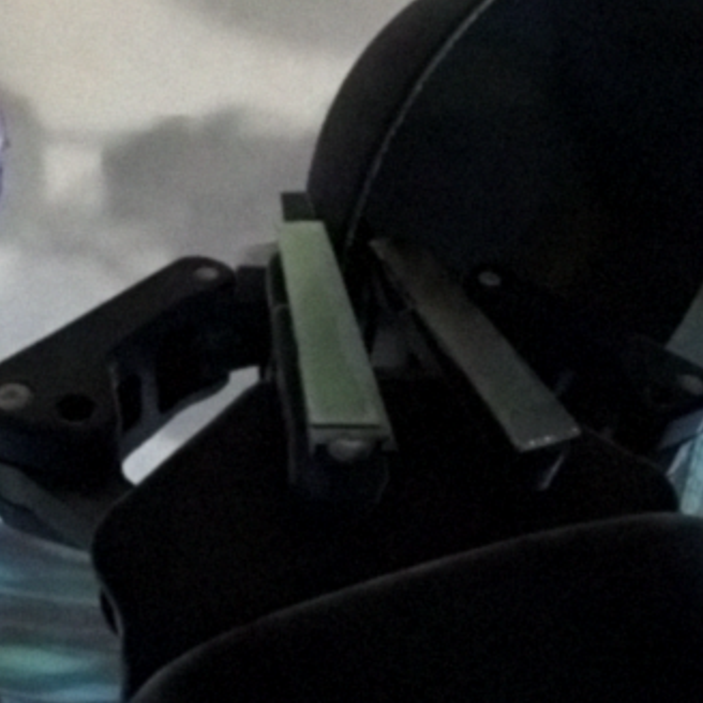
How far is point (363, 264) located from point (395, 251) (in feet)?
0.066

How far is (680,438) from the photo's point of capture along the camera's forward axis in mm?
105

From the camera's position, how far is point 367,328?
0.448 ft

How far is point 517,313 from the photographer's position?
4.90 inches

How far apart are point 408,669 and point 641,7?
0.681ft

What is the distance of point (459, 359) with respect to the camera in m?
0.092

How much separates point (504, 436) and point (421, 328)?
0.094 ft

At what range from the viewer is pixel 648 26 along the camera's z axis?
182mm

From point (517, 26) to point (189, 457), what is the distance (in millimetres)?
181

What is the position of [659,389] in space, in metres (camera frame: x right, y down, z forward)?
(0.055, 0.010, 0.106)

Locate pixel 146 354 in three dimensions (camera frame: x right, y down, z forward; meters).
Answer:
(-0.034, 0.001, 0.102)

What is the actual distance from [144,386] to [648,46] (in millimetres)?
201

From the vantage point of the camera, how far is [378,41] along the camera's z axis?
14.8cm

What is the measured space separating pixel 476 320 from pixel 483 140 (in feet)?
0.446

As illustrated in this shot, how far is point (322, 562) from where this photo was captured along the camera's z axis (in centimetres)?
7.3

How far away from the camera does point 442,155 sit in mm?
210

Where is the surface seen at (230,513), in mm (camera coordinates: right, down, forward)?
(-14, 21, 77)

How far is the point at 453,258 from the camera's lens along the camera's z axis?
24.1cm

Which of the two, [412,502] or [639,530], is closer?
[639,530]

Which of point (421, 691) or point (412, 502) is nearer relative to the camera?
point (421, 691)
